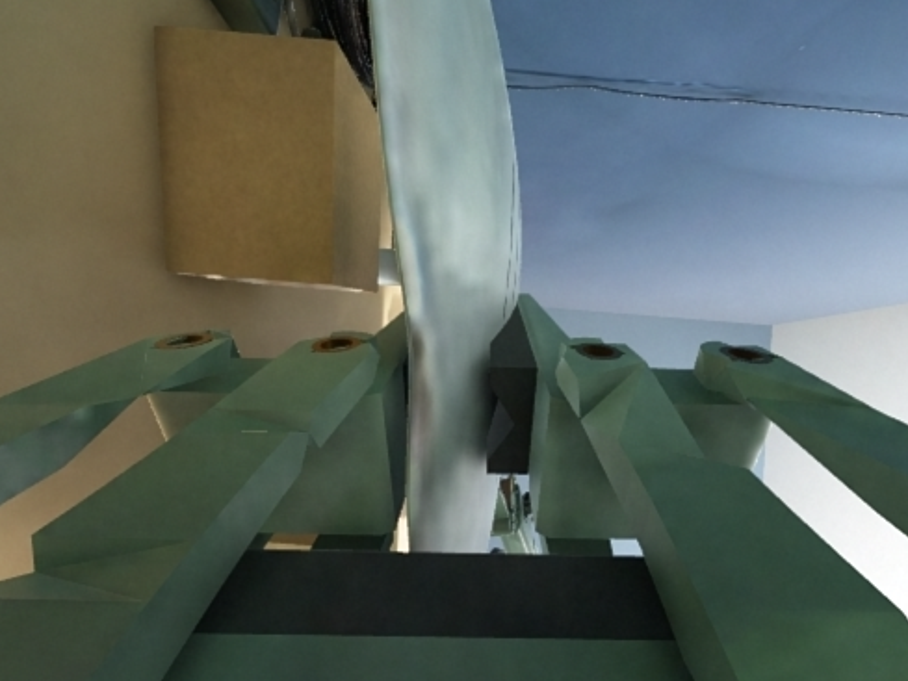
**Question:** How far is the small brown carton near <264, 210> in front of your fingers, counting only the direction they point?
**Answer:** 0.071 m along the approach axis.

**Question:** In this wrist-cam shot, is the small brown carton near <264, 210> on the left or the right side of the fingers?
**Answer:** Left, that's it.

